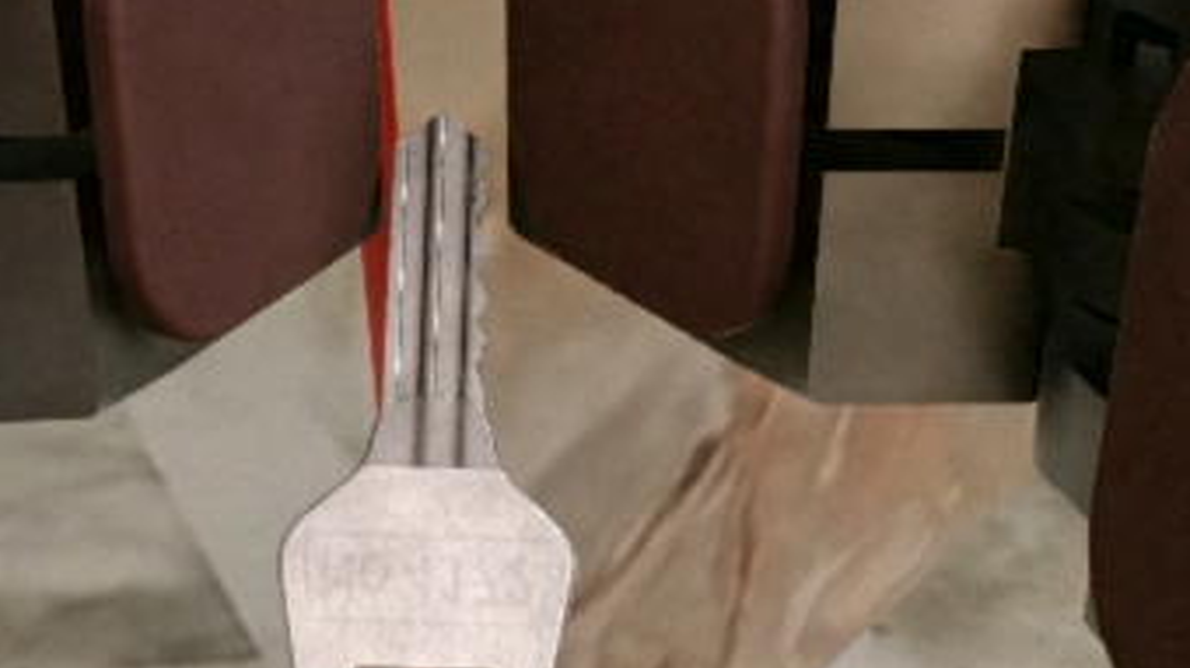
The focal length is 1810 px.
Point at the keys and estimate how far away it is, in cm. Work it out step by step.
Pixel: (474, 603)
Edges: (280, 584), (574, 584)
Span in the image = 574 − 280 = 294 px
Actual span ≈ 2.2 cm
Distance from the camera = focal length × actual span ÷ span in the image = 1810 × 2.2 ÷ 294 = 13.5 cm
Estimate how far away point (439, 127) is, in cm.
14.0
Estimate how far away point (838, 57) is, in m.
0.103
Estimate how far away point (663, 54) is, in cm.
11.3
